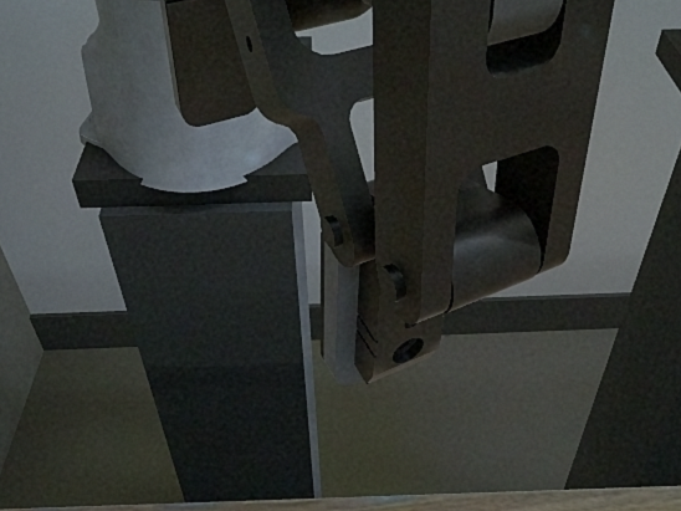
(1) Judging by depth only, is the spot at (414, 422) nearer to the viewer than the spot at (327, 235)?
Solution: nope
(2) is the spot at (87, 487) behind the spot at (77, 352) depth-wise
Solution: nope
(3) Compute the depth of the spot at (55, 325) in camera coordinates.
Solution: 153 cm
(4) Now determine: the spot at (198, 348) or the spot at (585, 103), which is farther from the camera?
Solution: the spot at (198, 348)
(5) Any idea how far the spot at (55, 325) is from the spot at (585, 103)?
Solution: 156 cm
